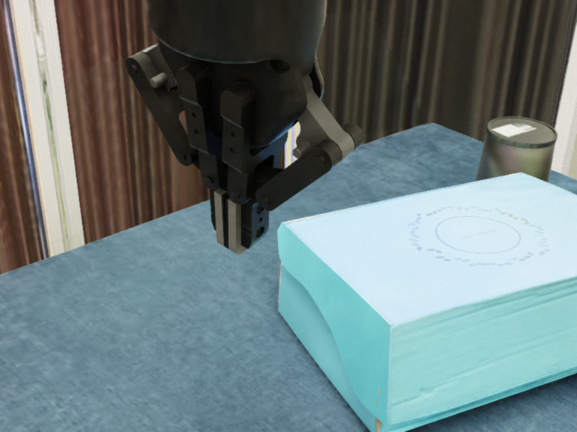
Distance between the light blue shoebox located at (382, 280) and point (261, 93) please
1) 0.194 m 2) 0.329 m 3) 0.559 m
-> 2) 0.329 m
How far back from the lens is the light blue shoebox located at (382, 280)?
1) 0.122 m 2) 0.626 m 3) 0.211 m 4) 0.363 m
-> 2) 0.626 m
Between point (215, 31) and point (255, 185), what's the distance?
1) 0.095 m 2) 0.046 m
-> 1) 0.095 m
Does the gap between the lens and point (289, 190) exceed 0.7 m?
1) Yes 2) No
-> 2) No
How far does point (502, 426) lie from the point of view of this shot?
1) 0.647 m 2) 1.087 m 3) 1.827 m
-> 1) 0.647 m
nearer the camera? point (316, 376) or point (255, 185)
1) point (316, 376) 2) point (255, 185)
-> 2) point (255, 185)
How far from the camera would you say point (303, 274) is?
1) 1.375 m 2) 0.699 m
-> 2) 0.699 m
